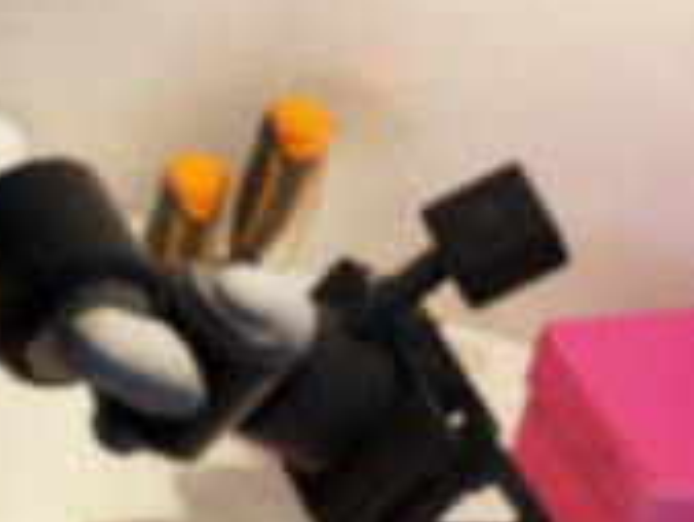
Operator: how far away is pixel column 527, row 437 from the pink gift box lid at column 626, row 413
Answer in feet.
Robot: 0.2 ft
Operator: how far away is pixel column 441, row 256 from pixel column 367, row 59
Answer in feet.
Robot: 0.6 ft
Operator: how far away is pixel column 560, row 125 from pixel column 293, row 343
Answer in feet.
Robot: 0.8 ft
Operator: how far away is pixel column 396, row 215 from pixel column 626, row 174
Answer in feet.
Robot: 0.3 ft
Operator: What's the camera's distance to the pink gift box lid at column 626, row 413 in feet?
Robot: 7.4 ft
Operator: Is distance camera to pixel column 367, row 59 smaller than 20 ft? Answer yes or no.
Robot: Yes
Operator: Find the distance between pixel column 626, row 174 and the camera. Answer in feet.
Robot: 7.7 ft
